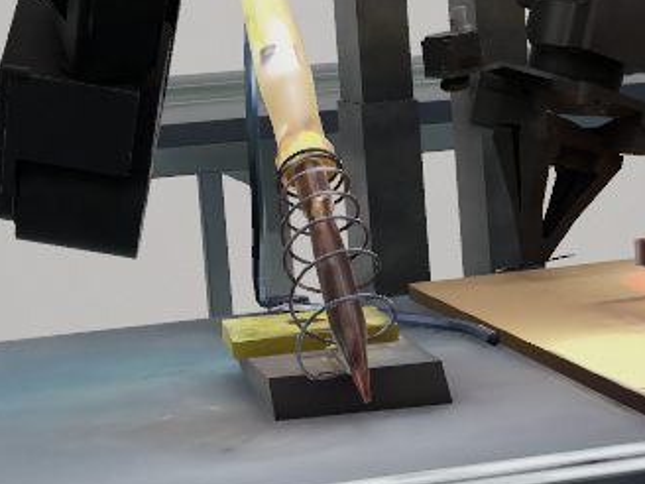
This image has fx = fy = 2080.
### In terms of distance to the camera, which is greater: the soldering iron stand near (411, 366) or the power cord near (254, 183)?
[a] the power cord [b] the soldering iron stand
[a]

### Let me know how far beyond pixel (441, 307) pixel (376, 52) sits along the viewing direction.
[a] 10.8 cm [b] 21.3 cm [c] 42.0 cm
[c]

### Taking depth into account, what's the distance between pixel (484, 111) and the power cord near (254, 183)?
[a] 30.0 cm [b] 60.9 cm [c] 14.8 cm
[c]

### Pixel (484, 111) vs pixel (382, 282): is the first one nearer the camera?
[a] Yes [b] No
[a]

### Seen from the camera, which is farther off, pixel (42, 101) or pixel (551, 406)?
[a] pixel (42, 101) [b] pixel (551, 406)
[a]

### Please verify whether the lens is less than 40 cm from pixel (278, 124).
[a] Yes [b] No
[b]

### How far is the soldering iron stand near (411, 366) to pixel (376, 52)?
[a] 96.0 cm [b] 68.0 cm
[b]

